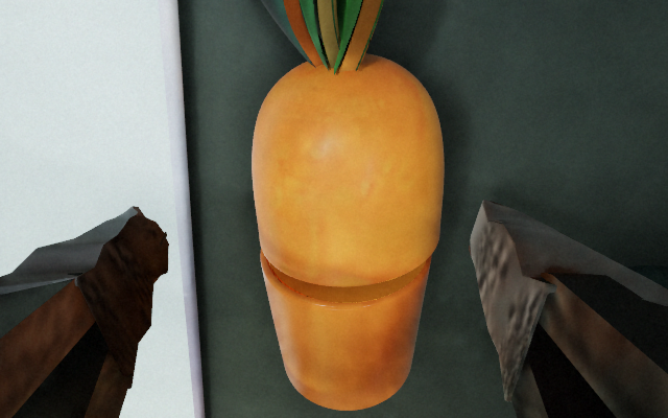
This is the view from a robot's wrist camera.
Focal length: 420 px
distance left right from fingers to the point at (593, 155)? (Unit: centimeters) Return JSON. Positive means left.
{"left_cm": -7}
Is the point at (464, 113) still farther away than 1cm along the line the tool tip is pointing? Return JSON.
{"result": true}
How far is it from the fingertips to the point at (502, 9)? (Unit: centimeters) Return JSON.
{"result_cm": 6}
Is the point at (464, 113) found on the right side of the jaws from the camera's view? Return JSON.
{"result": true}
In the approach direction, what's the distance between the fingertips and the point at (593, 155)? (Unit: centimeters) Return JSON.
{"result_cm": 3}
